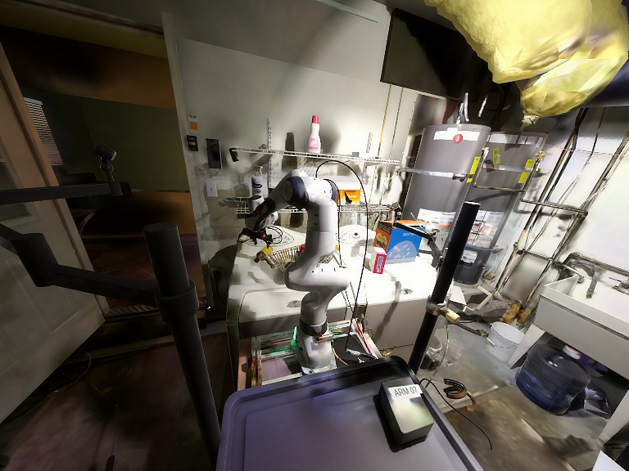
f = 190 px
- What is the distance between the white bottle at (314, 143) and the spot at pixel (172, 405), measured point to point?
- 196.4 cm
- Depth of the white bottle at (314, 143) from the viewer?
- 128.1 cm
- Does the slatted basket at (297, 252) fall at a range of less than 69 cm from the camera? (yes/no)
- no
- What's the depth of the spot at pixel (172, 405) in this frame?
- 126.8 cm
- Which one is less deep in the scene, the spot at pixel (408, 10) or the spot at pixel (227, 416)?
- the spot at pixel (227, 416)
- I'd like to know which is nearer the camera: the spot at pixel (52, 446) or the spot at pixel (320, 331).
- the spot at pixel (320, 331)
